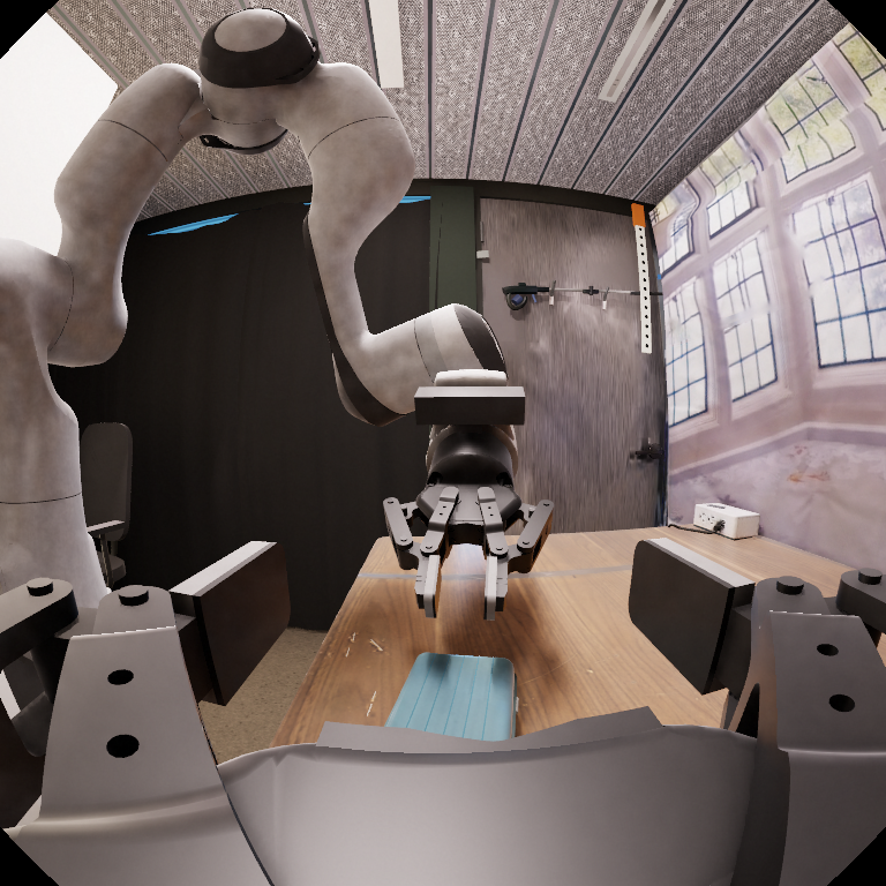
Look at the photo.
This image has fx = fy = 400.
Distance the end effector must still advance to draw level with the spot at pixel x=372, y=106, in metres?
0.214 metres
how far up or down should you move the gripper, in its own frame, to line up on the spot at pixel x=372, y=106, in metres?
up: 0.359 metres
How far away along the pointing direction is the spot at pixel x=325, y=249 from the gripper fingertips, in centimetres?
28.1 centimetres
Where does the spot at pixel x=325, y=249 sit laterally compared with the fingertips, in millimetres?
left: 124 millimetres
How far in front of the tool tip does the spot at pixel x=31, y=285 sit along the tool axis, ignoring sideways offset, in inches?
4.3 inches
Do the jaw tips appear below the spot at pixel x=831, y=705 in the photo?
no
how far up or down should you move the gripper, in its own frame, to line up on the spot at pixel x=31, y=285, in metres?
up: 0.167 metres
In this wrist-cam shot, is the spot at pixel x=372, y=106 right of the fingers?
no
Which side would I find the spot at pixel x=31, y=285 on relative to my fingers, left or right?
left
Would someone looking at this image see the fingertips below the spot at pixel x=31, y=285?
yes
